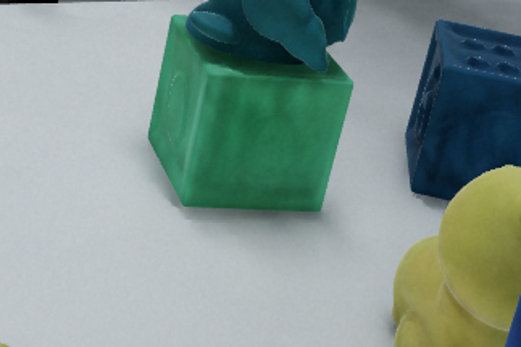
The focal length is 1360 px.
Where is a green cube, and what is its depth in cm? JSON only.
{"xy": [200, 99], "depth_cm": 47.5}
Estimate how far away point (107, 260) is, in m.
0.446
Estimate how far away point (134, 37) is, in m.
0.633
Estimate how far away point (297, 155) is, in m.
0.487
